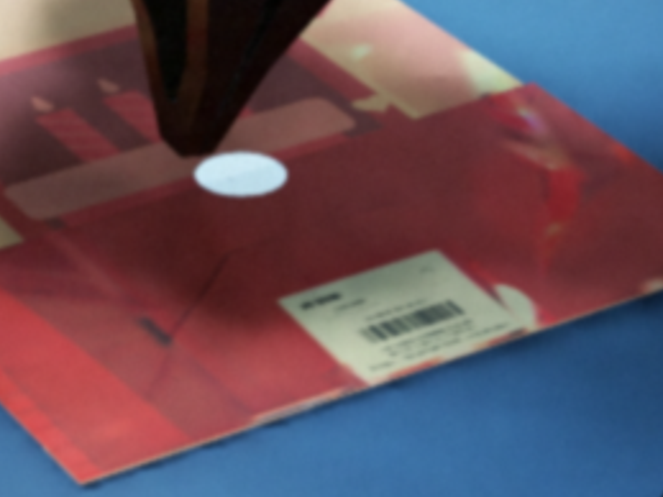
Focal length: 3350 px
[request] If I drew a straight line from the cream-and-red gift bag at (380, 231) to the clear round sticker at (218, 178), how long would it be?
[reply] 4.9cm
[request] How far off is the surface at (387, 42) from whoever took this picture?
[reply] 94.2cm
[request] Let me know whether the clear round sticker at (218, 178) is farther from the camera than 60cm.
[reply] yes
